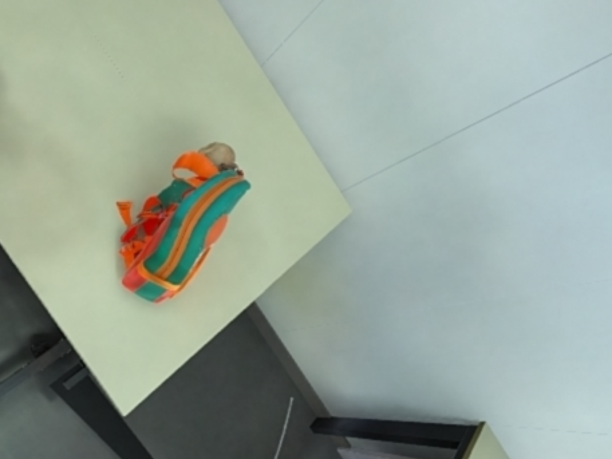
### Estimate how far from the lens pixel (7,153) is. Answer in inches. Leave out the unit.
25.7

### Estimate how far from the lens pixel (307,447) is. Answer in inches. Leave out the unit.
69.5

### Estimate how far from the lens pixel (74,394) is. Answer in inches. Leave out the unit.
47.8

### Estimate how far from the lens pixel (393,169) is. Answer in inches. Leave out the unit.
43.8

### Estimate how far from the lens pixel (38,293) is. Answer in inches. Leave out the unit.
24.5

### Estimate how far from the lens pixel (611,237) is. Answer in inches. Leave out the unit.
37.4

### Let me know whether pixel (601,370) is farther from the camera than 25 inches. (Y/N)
Y

